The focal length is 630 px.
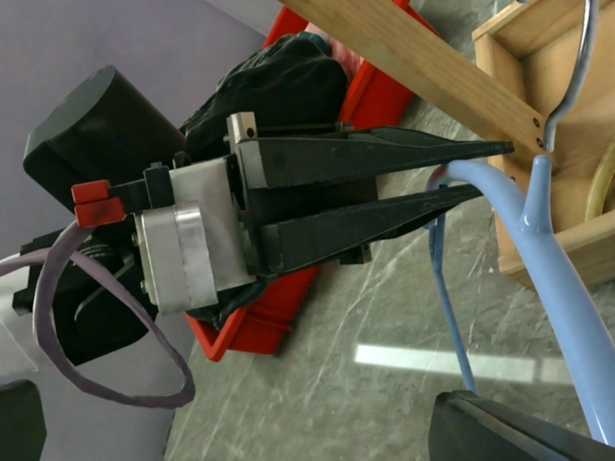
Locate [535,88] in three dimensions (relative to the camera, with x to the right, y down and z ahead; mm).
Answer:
(190, -118, 522)

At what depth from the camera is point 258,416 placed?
27.46 inches

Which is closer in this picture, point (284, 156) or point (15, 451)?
point (15, 451)

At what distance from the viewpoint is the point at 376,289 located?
23.97 inches

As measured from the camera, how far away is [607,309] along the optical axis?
411 millimetres

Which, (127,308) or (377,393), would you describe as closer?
(127,308)

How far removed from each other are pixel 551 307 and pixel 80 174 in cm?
26.1

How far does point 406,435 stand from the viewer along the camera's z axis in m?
0.513

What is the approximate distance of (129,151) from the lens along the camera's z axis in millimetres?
323

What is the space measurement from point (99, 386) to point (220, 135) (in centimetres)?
38.0

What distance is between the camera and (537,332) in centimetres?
44.7

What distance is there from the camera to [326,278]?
68.4 cm

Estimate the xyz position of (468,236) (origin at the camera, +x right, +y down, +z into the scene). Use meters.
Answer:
(0.137, 0.005, 0.535)

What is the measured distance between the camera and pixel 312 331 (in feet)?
2.200

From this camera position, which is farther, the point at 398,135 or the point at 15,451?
the point at 398,135

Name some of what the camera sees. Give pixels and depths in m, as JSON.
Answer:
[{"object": "blue hanger", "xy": [556, 277], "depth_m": 0.155}]

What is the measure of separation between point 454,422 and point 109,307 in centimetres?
30.9

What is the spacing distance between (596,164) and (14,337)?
40.0 centimetres
